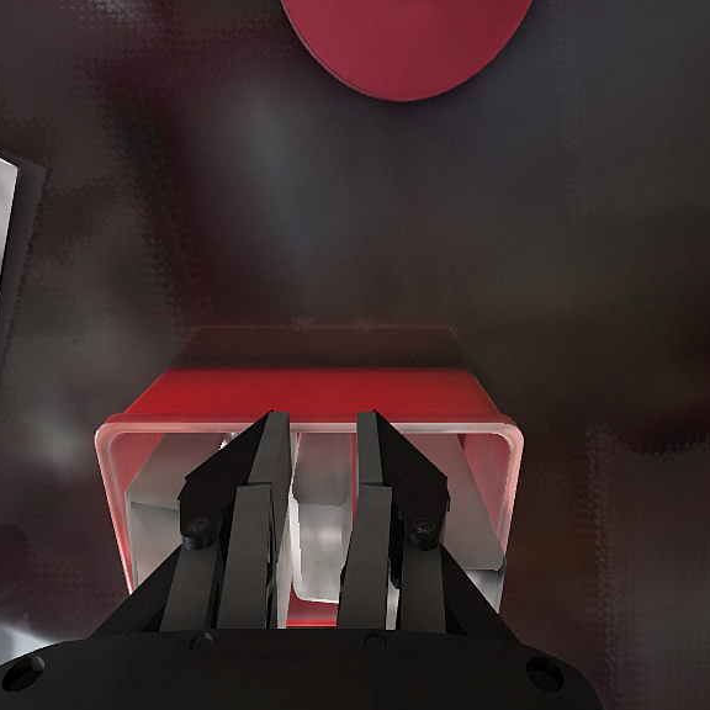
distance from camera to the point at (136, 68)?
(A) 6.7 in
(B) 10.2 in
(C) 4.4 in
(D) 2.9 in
(A) 6.7 in
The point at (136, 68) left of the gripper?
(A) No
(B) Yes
(B) Yes
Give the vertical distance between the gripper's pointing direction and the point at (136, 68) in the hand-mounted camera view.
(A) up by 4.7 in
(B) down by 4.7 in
(A) up by 4.7 in
